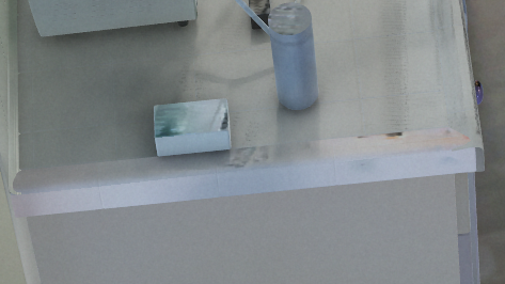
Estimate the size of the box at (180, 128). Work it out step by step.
True size ≈ 10.0 cm
Edge pixels: (154, 131), (229, 123)
Apparent size = √((229 - 154)² + (131 - 123)²) = 75 px
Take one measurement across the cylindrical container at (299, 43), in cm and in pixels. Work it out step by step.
True size ≈ 5.5 cm
Edge pixels: (273, 58), (314, 53)
Apparent size = √((314 - 273)² + (58 - 53)²) = 41 px
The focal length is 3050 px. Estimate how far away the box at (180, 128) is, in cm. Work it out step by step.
Depth = focal length × true size / apparent size = 3050 × 10.0 / 75 = 406.7 cm
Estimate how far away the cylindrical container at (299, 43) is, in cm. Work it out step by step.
Depth = focal length × true size / apparent size = 3050 × 5.5 / 41 = 409.1 cm
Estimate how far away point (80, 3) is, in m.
4.159
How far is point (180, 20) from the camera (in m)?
4.208
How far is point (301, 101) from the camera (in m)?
4.099
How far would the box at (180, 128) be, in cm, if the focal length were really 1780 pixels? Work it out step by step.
Depth = focal length × true size / apparent size = 1780 × 10.0 / 75 = 237.3 cm
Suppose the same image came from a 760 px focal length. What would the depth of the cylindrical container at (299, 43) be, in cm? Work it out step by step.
Depth = focal length × true size / apparent size = 760 × 5.5 / 41 = 102.0 cm
